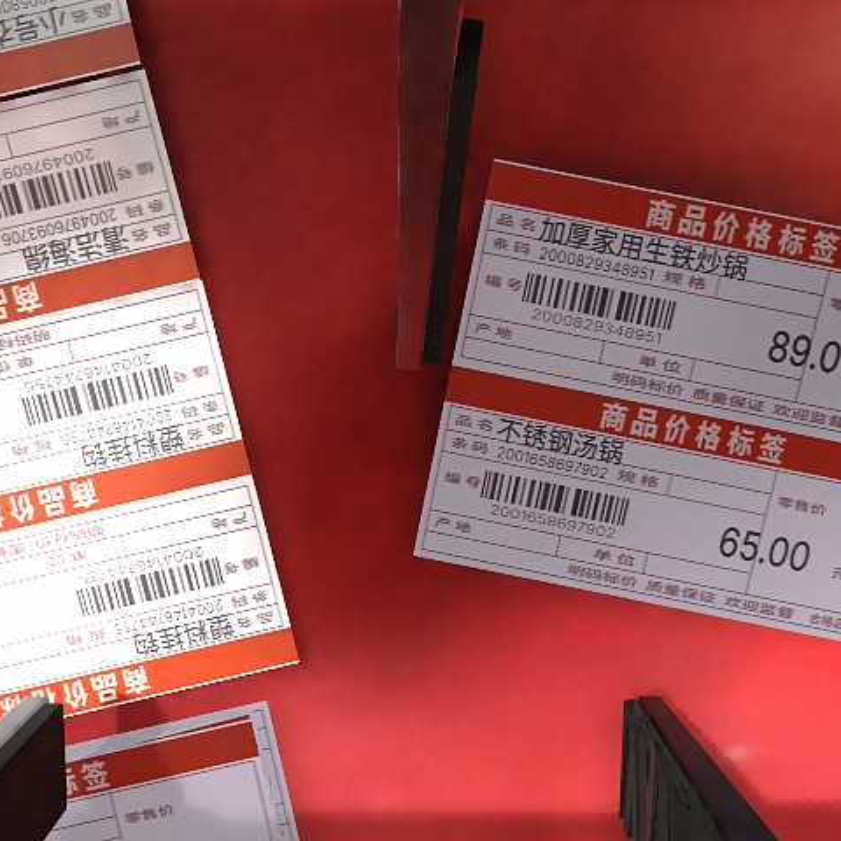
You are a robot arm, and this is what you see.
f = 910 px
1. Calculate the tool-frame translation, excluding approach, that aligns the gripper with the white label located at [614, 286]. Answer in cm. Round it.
right: 5, then up: 8
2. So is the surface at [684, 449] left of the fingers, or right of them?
right
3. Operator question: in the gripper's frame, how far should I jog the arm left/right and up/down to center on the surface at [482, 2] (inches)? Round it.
right: 1, then up: 5
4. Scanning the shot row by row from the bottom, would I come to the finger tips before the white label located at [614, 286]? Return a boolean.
True
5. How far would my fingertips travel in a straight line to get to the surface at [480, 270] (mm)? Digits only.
89
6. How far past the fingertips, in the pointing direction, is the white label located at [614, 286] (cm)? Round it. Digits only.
2
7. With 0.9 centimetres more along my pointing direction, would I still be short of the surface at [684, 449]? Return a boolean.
True
